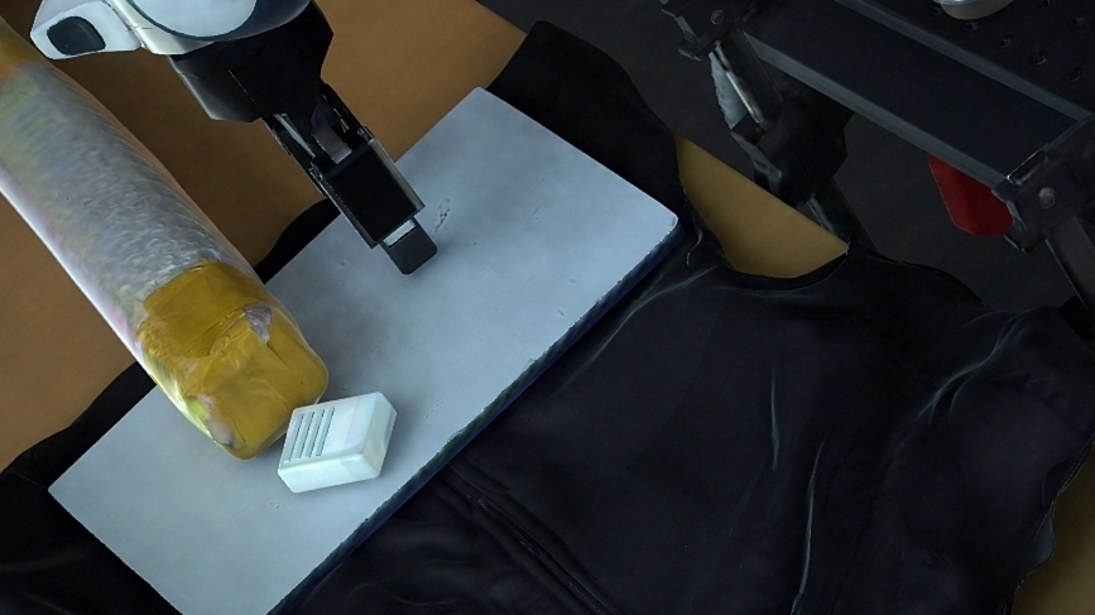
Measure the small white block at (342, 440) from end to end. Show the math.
Real size ≈ 5.4 cm
Endpoints: (282, 452), (391, 431)
Size in pixels = sqrt((391 - 282)^2 + (452 - 431)^2) = 111 px
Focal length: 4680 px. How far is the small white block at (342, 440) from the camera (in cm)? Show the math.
Distance from the camera = focal length * real size / size in pixels = 4680 * 5.4 / 111 = 227.7 cm
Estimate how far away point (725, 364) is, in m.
2.113
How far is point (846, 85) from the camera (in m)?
2.167
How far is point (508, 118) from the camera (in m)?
2.342
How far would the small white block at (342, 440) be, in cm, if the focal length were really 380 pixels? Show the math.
Distance from the camera = focal length * real size / size in pixels = 380 * 5.4 / 111 = 18.5 cm
